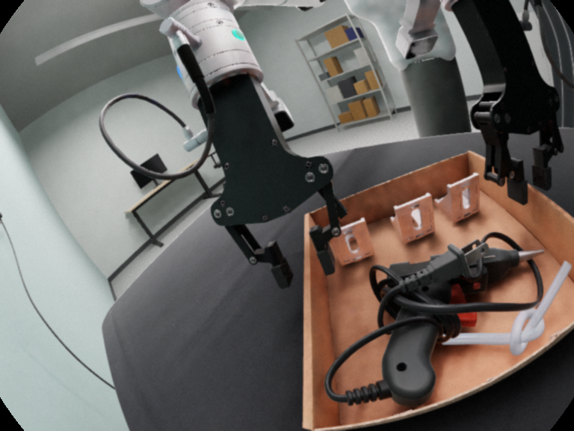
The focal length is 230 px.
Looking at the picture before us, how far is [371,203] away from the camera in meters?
0.24

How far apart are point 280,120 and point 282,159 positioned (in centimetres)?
13.8

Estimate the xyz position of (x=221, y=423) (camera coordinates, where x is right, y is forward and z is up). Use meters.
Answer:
(-0.049, 0.122, -0.157)

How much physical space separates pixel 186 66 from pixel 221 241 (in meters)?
0.32

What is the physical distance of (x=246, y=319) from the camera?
0.21 meters

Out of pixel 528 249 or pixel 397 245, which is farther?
pixel 397 245

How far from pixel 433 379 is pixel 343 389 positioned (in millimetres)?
67

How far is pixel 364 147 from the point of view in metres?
0.46

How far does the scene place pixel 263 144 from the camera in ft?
0.47

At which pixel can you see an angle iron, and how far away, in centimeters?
(453, 202), 17.0 centimeters

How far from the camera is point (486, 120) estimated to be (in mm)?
101

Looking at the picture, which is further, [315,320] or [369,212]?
[369,212]

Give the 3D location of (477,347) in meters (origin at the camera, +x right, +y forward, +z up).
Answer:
(0.116, 0.092, -0.080)

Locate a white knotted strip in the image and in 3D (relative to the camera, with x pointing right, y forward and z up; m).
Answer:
(516, 341), at (0.122, 0.068, -0.067)

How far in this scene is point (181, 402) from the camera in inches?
5.87

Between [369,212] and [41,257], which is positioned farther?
[41,257]

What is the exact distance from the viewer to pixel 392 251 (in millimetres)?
199

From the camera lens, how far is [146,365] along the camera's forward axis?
205 millimetres

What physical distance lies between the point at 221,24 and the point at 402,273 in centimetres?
21.5
